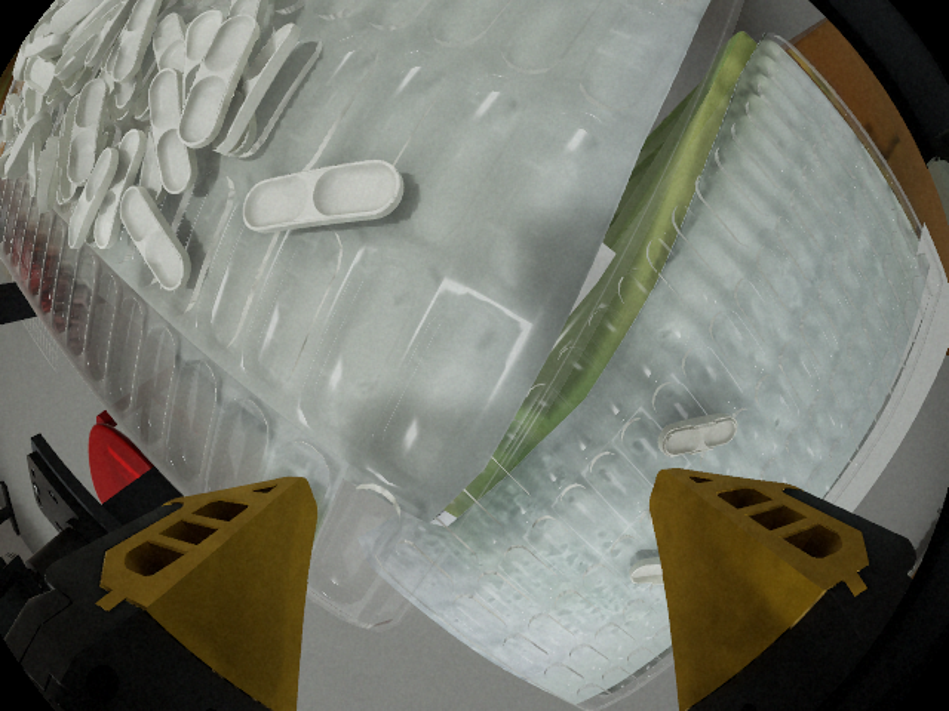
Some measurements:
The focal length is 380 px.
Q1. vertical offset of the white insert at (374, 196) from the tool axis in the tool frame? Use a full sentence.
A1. The TCP, moving up or down in gripper coordinates to center on the white insert at (374, 196), needs to go 7.0 cm up.

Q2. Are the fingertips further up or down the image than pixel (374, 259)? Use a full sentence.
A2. In the image, the fingertips appear further down.

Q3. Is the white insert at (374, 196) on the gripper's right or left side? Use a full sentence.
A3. The white insert at (374, 196) lies to the gripper's left.

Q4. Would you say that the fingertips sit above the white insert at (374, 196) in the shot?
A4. No.

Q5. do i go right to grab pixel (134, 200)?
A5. No

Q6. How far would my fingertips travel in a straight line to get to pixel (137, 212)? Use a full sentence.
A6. The gap from the gripper tips to pixel (137, 212) is around 19.6 cm.

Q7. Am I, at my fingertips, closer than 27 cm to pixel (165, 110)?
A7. Yes

